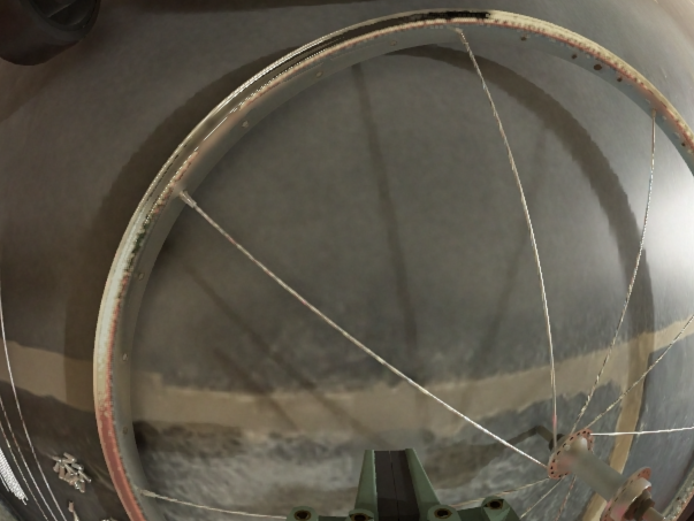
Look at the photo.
<question>From this vantage point, how far off is pixel (297, 515), in inches? Roughly is fine.</question>
<answer>3 in</answer>
<question>Less than 4 in between the lens and the spoked bicycle wheel at pixel (175, 184)? Yes or no?</question>
<answer>no</answer>
<question>Give me the depth of pixel (213, 143). (Unit: inches) Roughly is fine.</question>
<answer>6 in</answer>
<question>Need depth of pixel (601, 60) from the camera. (Unit: inches) Roughly is fine.</question>
<answer>6 in</answer>
<question>Quick one: depth of pixel (126, 252), in inches? Roughly is fine.</question>
<answer>6 in</answer>
<question>Between pixel (297, 515) and the spoked bicycle wheel at pixel (175, 184), how far is it, in inches? Roughly is fine.</question>
<answer>6 in</answer>
